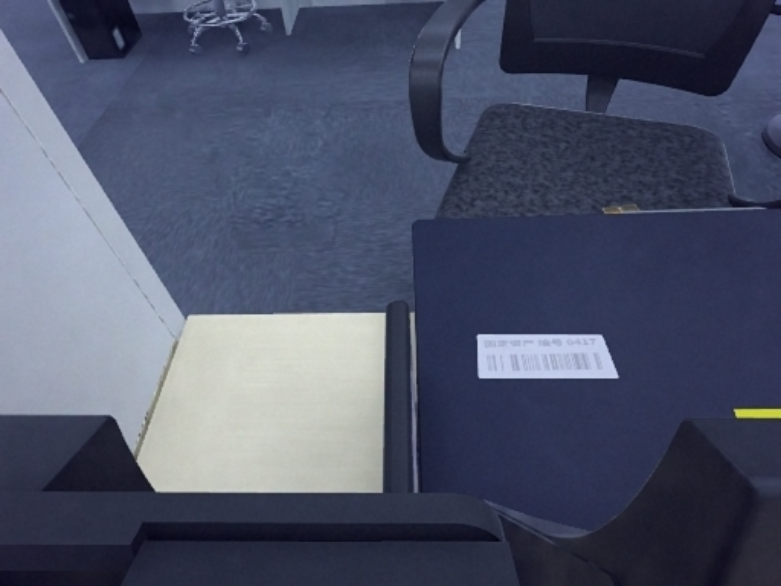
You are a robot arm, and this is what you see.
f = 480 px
Question: Nearer to the end effector: the spot at (545,487) or the spot at (761,345)? Use a full sentence.
Answer: When the spot at (761,345) and the spot at (545,487) are compared by distance to the fingertips, the closer is the spot at (545,487).

Question: need to line up on the spot at (646,357), how much each way
I need it in inches. No need to be exact. Use a full sentence.
Answer: Before approaching the spot at (646,357), the arm must first move 5 in right and 0 in up.

Question: Estimate the distance between the camera and the spot at (646,357). I need it in inches. No need to be exact. Use a full sentence.
Answer: In this image, the depth of the spot at (646,357) is roughly 9 in.

